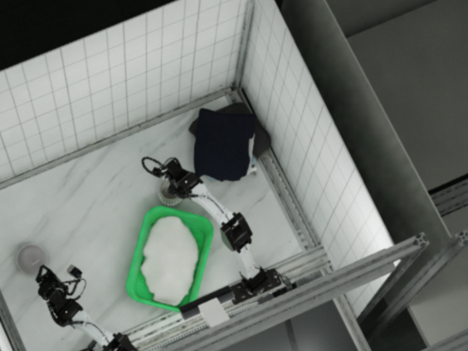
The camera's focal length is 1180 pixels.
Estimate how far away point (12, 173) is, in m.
4.525
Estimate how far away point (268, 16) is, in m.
3.874
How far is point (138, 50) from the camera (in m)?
3.955
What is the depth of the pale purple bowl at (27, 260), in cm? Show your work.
Real span: about 11.2 cm
Opposite edges: (20, 269), (42, 248)
Span in the image = sqrt((42 - 20)^2 + (269 - 248)^2) = 30 px
Depth = focal length * real span / span in the image = 1180 * 11.2 / 30 = 440.5 cm
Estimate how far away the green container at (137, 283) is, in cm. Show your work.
Real span: about 37.5 cm
Opposite edges: (157, 306), (182, 210)
Span in the image = sqrt((182 - 157)^2 + (306 - 210)^2) = 99 px
Depth = focal length * real span / span in the image = 1180 * 37.5 / 99 = 447.0 cm
